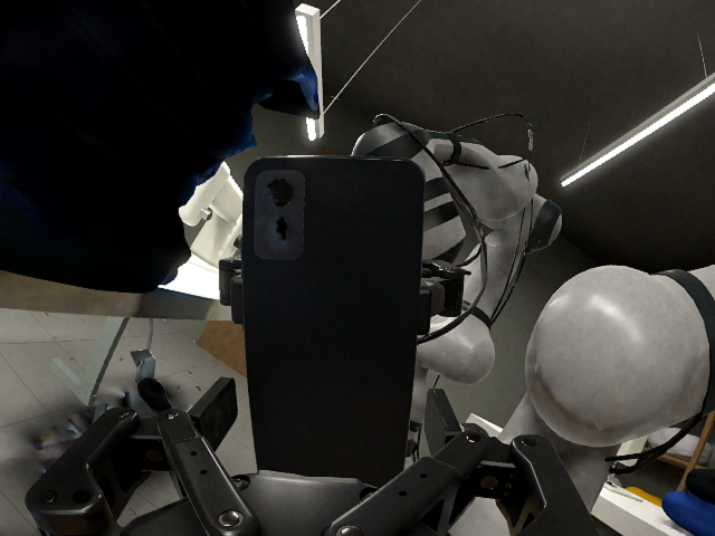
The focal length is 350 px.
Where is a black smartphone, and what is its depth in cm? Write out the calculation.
Location: (307, 237)
Opposite edges: (243, 317), (417, 323)
Size in pixels = √((417 - 243)² + (323 - 317)²) = 174 px
Physical size ≈ 7.5 cm
Distance from the camera = focal length × physical size / size in pixels = 350 × 7.5 / 174 = 15.1 cm
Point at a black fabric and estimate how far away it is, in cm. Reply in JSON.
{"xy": [31, 243], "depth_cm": 11.5}
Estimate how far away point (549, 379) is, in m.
0.154
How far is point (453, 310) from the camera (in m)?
0.189
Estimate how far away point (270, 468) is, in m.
0.155
